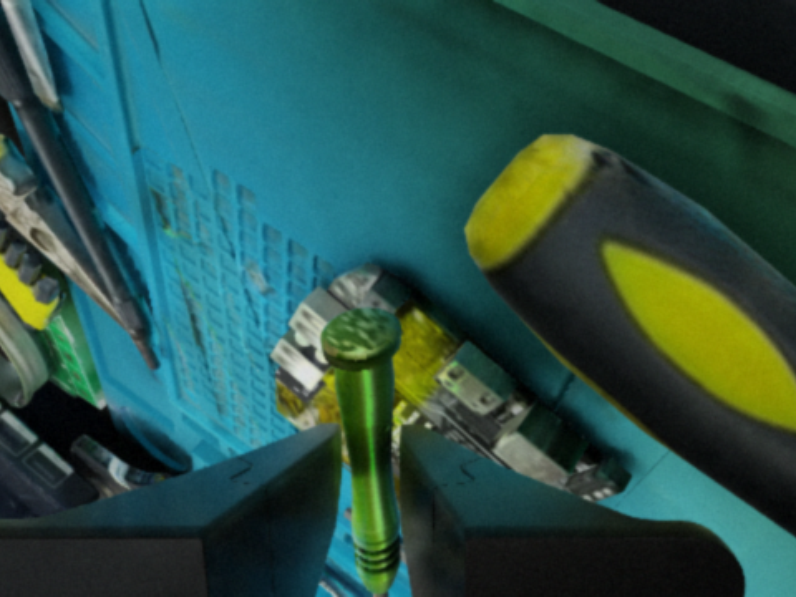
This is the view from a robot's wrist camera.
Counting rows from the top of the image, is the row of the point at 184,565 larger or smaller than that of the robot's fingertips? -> Larger
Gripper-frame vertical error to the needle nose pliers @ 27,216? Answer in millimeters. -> 23 mm up
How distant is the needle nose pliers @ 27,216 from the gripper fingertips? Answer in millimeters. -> About 144 mm
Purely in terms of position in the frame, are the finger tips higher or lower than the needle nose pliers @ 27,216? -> Lower
